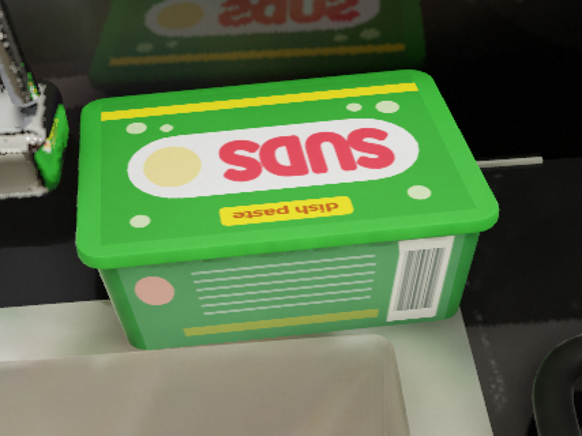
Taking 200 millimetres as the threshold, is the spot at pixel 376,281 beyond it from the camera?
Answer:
yes
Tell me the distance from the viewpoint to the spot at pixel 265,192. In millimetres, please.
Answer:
372
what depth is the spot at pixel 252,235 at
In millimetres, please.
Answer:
354
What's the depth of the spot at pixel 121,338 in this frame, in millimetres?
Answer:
392
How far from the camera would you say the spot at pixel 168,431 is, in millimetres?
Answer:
412
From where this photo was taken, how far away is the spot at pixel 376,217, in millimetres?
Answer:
358
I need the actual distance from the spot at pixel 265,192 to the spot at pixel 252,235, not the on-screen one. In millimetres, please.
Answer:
23
